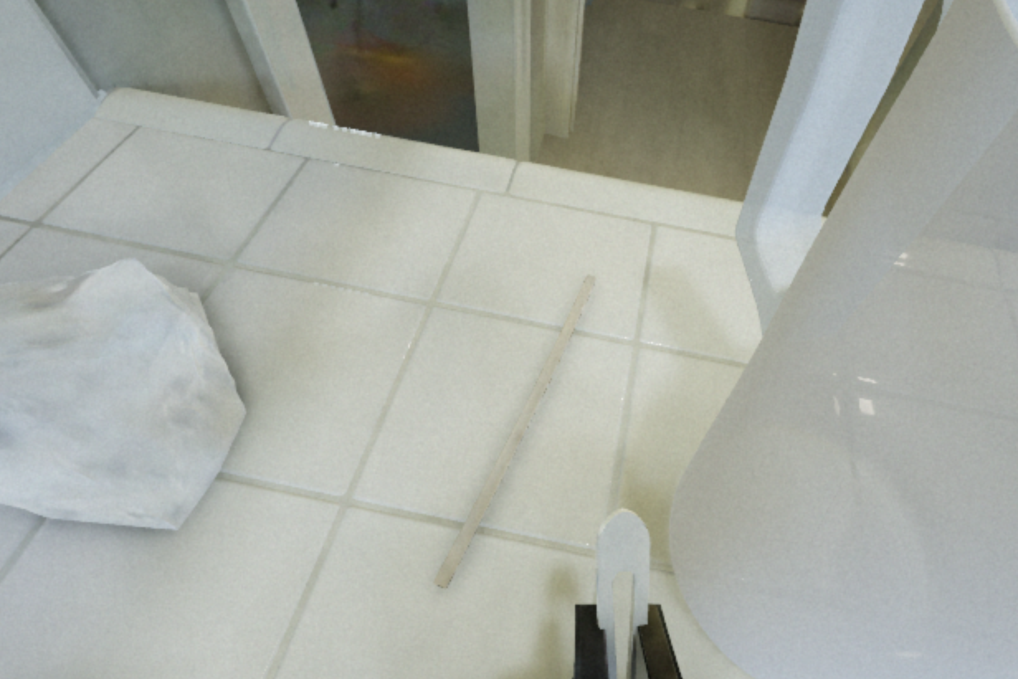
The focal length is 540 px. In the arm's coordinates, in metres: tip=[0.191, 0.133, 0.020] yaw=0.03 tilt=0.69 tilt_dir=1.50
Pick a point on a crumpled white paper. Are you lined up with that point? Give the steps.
Crumpled white paper: pixel (42, 377)
Going straight down, the gripper lands at: (589, 662)
Error right in the image ≈ -0.210 m
Error up in the image ≈ 0.091 m
Image right, in the arm's axes = (cos(yaw), sin(yaw)) = (cos(0.03), sin(0.03)) = (1.000, 0.030)
Image up, in the arm's axes = (-sin(yaw), cos(yaw)) = (-0.030, 1.000)
Move = error right × image right + error up × image up = -0.210 × (1.000, 0.030) + 0.091 × (-0.030, 1.000) = (-0.213, 0.085) m
Goal = tip + move = (0.191, 0.133) + (-0.213, 0.085) = (-0.022, 0.218) m
Distance to move = √((-0.213)² + 0.085²) = 0.229 m
Lined up (within 0.02 m)? 0.229 ≥ 0.02, so no
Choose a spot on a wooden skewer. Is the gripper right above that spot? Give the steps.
Wooden skewer: pixel (504, 455)
Going straight down, the gripper lands at: (589, 662)
Error right in the image ≈ -0.038 m
Error up in the image ≈ 0.082 m
Image right, in the arm's axes = (cos(yaw), sin(yaw)) = (cos(0.03), sin(0.03)) = (1.000, 0.030)
Image up, in the arm's axes = (-sin(yaw), cos(yaw)) = (-0.030, 1.000)
Move = error right × image right + error up × image up = -0.038 × (1.000, 0.030) + 0.082 × (-0.030, 1.000) = (-0.040, 0.081) m
Goal = tip + move = (0.191, 0.133) + (-0.040, 0.081) = (0.151, 0.214) m
Distance to move = √((-0.040)² + 0.081²) = 0.090 m
Lined up (within 0.02 m)? 0.090 ≥ 0.02, so no
